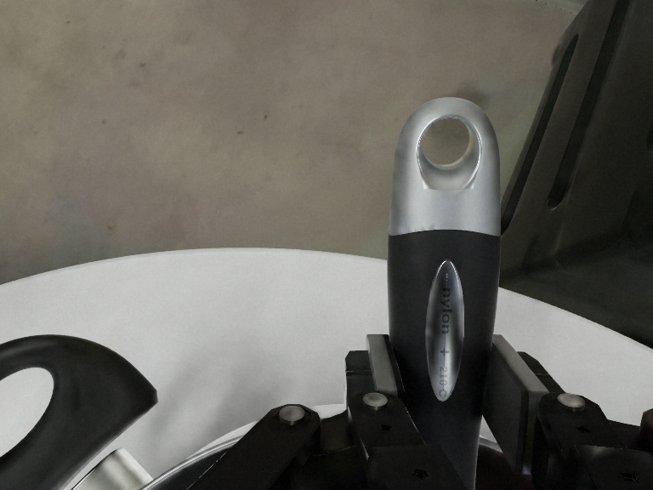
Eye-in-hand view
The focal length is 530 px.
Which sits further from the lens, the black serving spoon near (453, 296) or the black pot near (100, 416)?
the black pot

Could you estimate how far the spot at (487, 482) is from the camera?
267 millimeters

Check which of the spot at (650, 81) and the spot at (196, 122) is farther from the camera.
the spot at (196, 122)

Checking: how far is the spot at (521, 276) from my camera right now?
717 millimeters

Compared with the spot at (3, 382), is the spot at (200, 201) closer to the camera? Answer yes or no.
no

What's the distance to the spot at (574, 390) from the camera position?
281 millimeters

